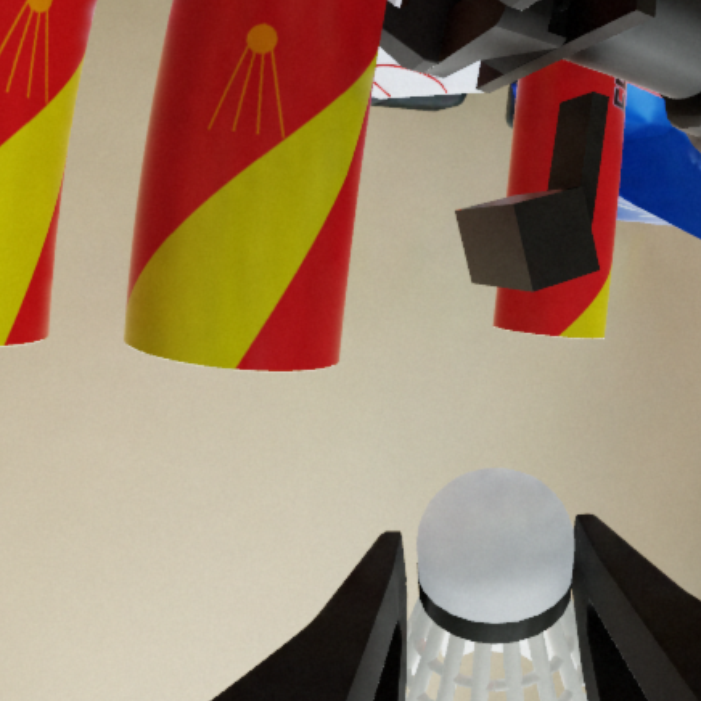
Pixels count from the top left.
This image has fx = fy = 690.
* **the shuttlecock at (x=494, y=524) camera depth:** 90 mm
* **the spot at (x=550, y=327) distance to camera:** 314 mm
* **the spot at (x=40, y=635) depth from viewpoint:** 1007 mm
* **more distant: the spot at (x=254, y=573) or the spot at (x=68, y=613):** the spot at (x=254, y=573)
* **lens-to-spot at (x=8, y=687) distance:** 984 mm
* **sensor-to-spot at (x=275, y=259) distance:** 154 mm
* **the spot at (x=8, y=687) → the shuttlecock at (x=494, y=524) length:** 1217 mm
